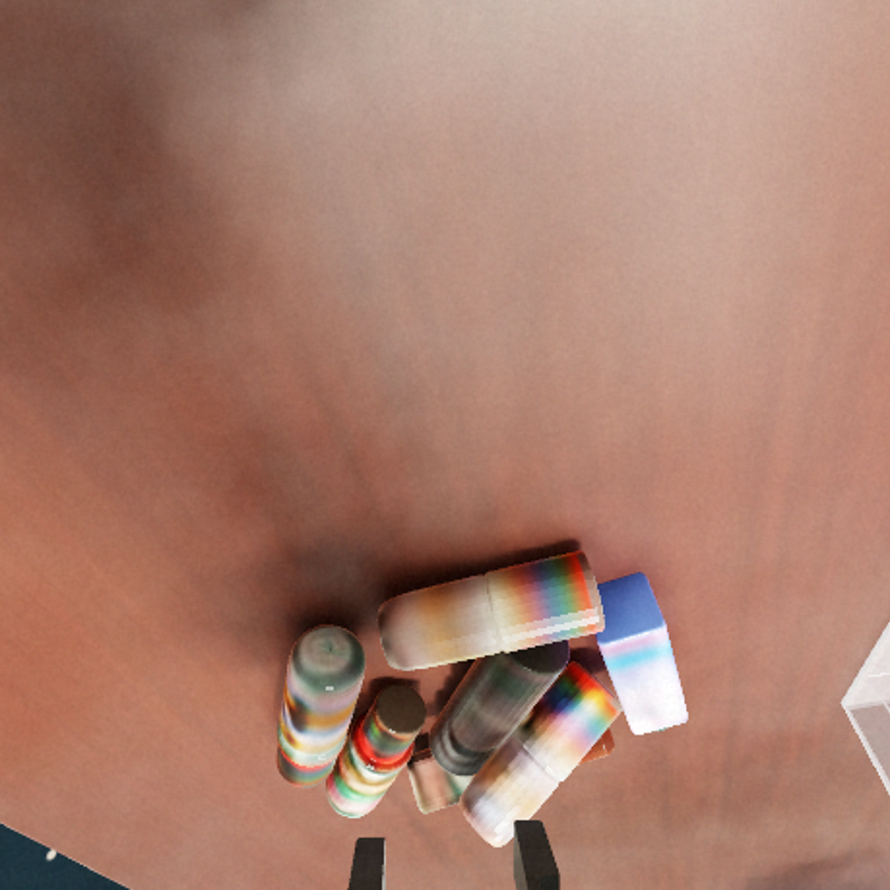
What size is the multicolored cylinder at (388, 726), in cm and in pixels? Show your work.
Actual span ≈ 3.1 cm
Opposite edges: (366, 771), (408, 686)
Span in pixels = √((408 - 366)² + (771 - 686)²) = 95 px
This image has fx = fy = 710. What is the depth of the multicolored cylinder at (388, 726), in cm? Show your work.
Distance = focal length · actual span / span in pixels = 710 · 3.1 / 95 = 23.2 cm
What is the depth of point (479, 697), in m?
0.22
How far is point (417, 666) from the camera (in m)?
0.19
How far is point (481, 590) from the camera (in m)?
0.19
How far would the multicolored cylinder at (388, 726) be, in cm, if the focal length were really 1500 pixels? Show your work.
Distance = focal length · actual span / span in pixels = 1500 · 3.1 / 95 = 48.9 cm
